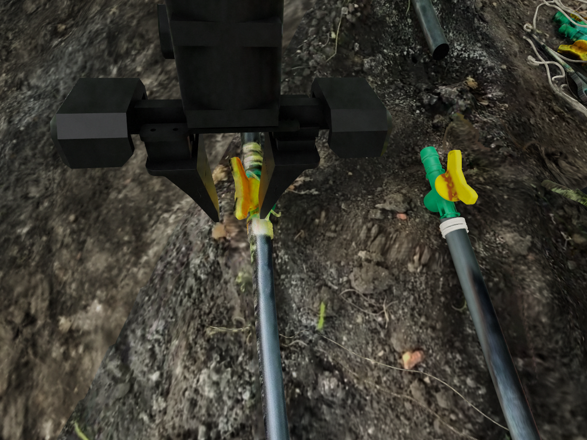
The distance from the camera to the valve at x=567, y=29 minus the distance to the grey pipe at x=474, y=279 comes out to 291 millimetres.
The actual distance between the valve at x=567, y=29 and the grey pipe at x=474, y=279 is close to 553 millimetres.
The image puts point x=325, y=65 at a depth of 403 millimetres.
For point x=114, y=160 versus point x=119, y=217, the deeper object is point x=119, y=217.
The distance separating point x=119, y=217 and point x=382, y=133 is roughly 344 millimetres.
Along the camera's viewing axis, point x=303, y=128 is 216 millimetres out.
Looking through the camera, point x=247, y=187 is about 286 millimetres away.
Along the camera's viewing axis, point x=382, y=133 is 203 millimetres out.
